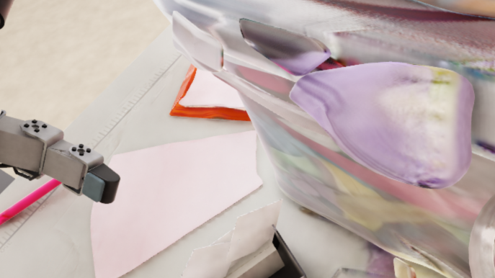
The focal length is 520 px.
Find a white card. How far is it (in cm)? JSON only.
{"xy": [251, 226], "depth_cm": 41.8}
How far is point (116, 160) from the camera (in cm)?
58.2
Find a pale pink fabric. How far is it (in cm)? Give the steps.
Pixel: (153, 181)
Opposite edges: (90, 233), (248, 131)
Span in the image = √((248 − 90)² + (233 − 131)²) = 188 px
Actual span ≈ 19.0 cm
Depth = focal length × actual span ÷ span in the image = 520 × 19.0 ÷ 188 = 52.6 cm
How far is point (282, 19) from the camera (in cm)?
25.5
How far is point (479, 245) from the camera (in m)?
0.242
